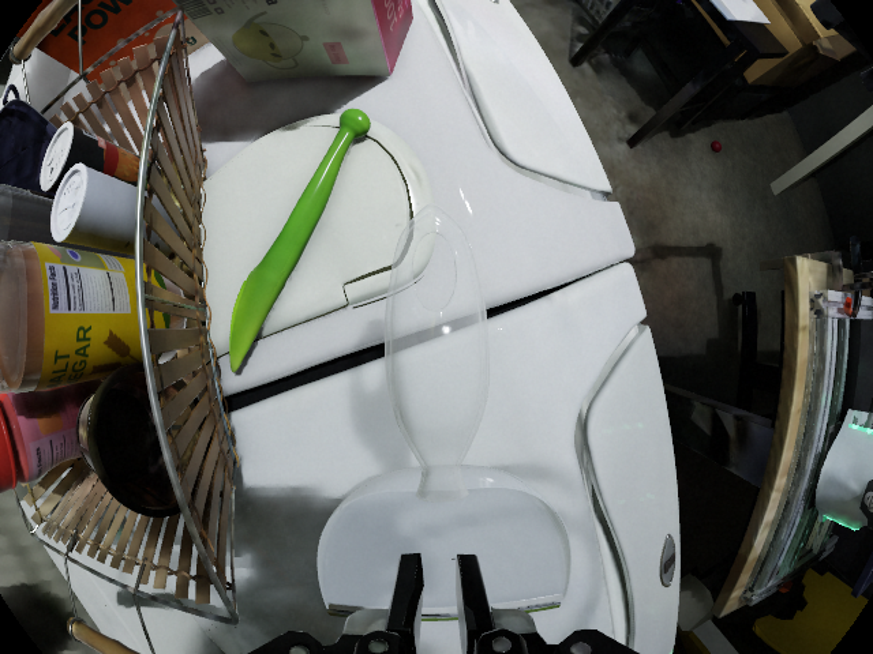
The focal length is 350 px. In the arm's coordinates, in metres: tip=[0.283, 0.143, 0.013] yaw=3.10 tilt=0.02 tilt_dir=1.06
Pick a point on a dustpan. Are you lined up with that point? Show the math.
Dustpan: pixel (502, 518)
Where the gripper would land: (440, 468)
Error right in the picture ≈ 0.044 m
Error up in the picture ≈ -0.053 m
Picture right, in the arm's axes = (cos(yaw), sin(yaw)) = (cos(3.10), sin(3.10)) = (-0.999, 0.042)
Picture up, in the arm's axes = (-sin(yaw), cos(yaw)) = (-0.042, -0.999)
Move = error right × picture right + error up × picture up = 0.044 × (-0.999, 0.042) + (-0.053) × (-0.042, -0.999) = (-0.042, 0.055) m
Target = tip + move = (0.283, 0.143) + (-0.042, 0.055) = (0.241, 0.198) m
Distance to move = √((-0.042)² + 0.055²) = 0.069 m
Lined up (within 0.02 m)? 0.069 ≥ 0.02, so no
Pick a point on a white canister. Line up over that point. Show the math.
White canister: pixel (94, 209)
Where the gripper would land: (440, 468)
Error right in the picture ≈ -0.167 m
Error up in the picture ≈ 0.142 m
Picture right, in the arm's axes = (cos(yaw), sin(yaw)) = (cos(3.10), sin(3.10)) = (-0.999, 0.042)
Picture up, in the arm's axes = (-sin(yaw), cos(yaw)) = (-0.042, -0.999)
Move = error right × picture right + error up × picture up = -0.167 × (-0.999, 0.042) + 0.142 × (-0.042, -0.999) = (0.161, -0.149) m
Target = tip + move = (0.283, 0.143) + (0.161, -0.149) = (0.444, -0.006) m
Distance to move = √(0.161² + (-0.149)²) = 0.219 m
Lined up before the move (within 0.02 m)? 0.219 ≥ 0.02, so no
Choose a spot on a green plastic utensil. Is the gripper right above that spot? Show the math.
Green plastic utensil: pixel (288, 252)
Where the gripper would land: (440, 468)
Error right in the picture ≈ -0.086 m
Error up in the picture ≈ 0.124 m
Picture right, in the arm's axes = (cos(yaw), sin(yaw)) = (cos(3.10), sin(3.10)) = (-0.999, 0.042)
Picture up, in the arm's axes = (-sin(yaw), cos(yaw)) = (-0.042, -0.999)
Move = error right × picture right + error up × picture up = -0.086 × (-0.999, 0.042) + 0.124 × (-0.042, -0.999) = (0.081, -0.127) m
Target = tip + move = (0.283, 0.143) + (0.081, -0.127) = (0.364, 0.016) m
Distance to move = √(0.081² + (-0.127)²) = 0.151 m
Lined up (within 0.02 m)? 0.151 ≥ 0.02, so no
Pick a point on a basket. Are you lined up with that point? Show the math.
Basket: pixel (191, 170)
Where the gripper would land: (440, 468)
Error right in the picture ≈ -0.154 m
Error up in the picture ≈ 0.179 m
Picture right, in the arm's axes = (cos(yaw), sin(yaw)) = (cos(3.10), sin(3.10)) = (-0.999, 0.042)
Picture up, in the arm's axes = (-sin(yaw), cos(yaw)) = (-0.042, -0.999)
Move = error right × picture right + error up × picture up = -0.154 × (-0.999, 0.042) + 0.179 × (-0.042, -0.999) = (0.146, -0.185) m
Target = tip + move = (0.283, 0.143) + (0.146, -0.185) = (0.429, -0.042) m
Distance to move = √(0.146² + (-0.185)²) = 0.236 m
Lined up (within 0.02 m)? 0.236 ≥ 0.02, so no
